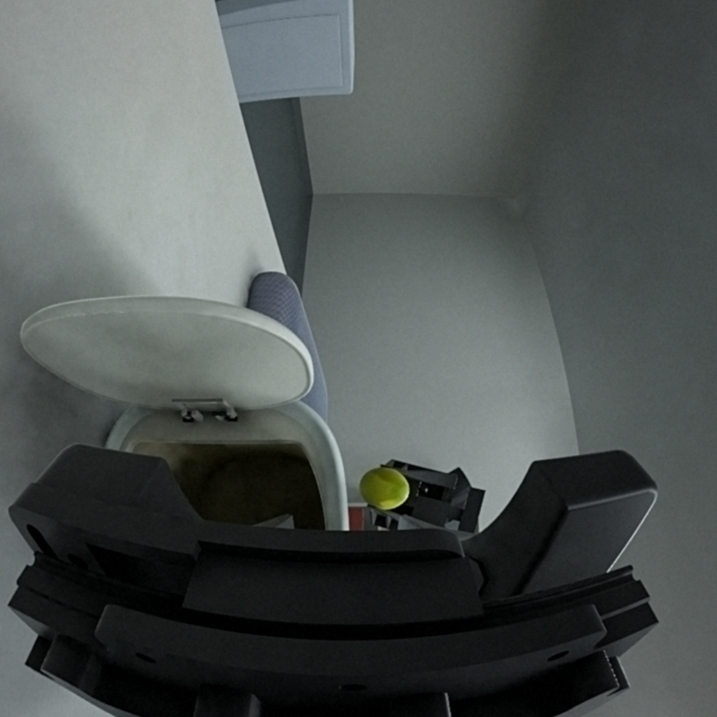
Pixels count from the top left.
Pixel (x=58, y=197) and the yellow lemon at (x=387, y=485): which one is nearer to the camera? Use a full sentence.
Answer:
Between the yellow lemon at (x=387, y=485) and pixel (x=58, y=197), the nearer to the camera turns out to be pixel (x=58, y=197).
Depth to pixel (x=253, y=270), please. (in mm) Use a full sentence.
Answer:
The picture puts pixel (x=253, y=270) at a depth of 452 millimeters.
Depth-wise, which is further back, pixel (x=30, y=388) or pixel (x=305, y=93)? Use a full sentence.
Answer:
Between pixel (x=30, y=388) and pixel (x=305, y=93), the greater distance from the camera belongs to pixel (x=305, y=93).
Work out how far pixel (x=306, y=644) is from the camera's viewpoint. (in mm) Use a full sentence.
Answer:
Pixel (x=306, y=644) has a depth from the camera of 26 millimeters.
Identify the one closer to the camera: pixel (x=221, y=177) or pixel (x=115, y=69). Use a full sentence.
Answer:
In the depth comparison of pixel (x=221, y=177) and pixel (x=115, y=69), the closer one is pixel (x=115, y=69).
